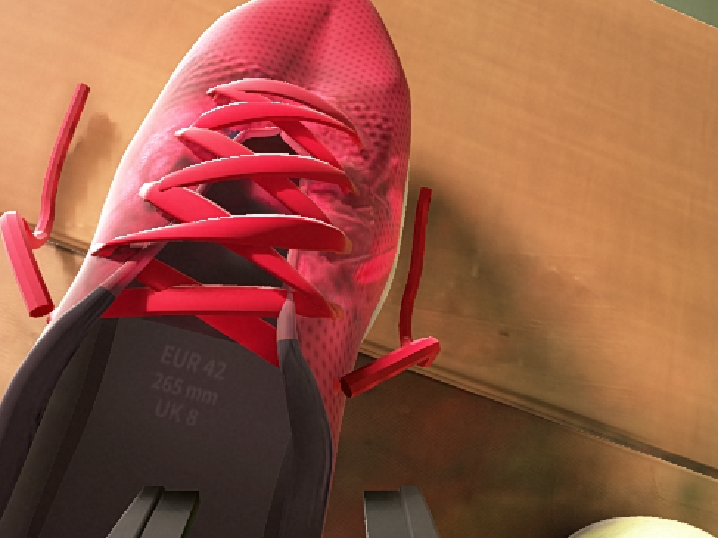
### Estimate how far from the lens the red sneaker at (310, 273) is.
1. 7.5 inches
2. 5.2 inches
2. 5.2 inches

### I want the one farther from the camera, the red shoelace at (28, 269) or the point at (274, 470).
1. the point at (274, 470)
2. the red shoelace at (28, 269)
1. the point at (274, 470)

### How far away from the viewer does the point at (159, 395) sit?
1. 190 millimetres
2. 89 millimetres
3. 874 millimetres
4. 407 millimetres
1. 190 millimetres

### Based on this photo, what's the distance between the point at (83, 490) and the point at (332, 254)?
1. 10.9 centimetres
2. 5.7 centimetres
1. 10.9 centimetres

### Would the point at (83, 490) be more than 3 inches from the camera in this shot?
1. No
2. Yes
2. Yes

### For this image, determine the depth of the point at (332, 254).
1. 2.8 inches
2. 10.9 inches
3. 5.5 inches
3. 5.5 inches

